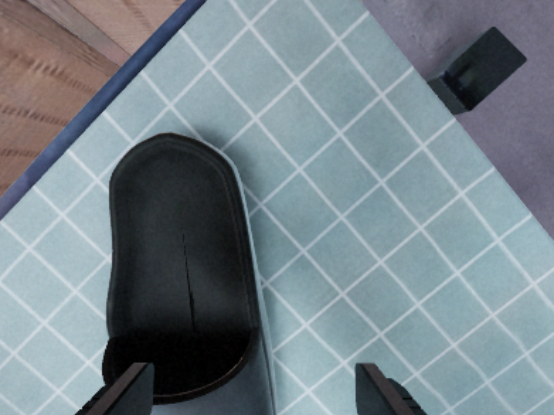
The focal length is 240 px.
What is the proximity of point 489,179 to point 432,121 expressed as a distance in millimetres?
61

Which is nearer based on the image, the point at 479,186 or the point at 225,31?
the point at 225,31

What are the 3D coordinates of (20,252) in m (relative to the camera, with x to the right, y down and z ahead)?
(-0.198, 0.034, 0.176)

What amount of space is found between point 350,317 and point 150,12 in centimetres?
44.2

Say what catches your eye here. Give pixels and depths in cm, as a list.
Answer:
- black box (469, 71): 75.6 cm

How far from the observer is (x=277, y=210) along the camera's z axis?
0.181 m

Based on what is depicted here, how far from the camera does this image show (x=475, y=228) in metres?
0.191

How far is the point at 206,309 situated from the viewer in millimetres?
165

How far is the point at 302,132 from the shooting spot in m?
0.173

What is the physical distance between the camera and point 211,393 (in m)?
0.126

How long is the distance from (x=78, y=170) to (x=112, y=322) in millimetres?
109

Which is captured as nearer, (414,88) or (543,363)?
(414,88)

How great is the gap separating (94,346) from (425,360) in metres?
0.271

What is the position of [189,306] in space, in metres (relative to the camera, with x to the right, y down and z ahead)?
(-0.061, 0.067, 0.164)

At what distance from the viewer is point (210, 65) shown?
0.530ft

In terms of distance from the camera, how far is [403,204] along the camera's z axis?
18.5 cm

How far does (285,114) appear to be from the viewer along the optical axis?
0.170 m

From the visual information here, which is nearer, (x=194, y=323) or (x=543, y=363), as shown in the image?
(x=194, y=323)
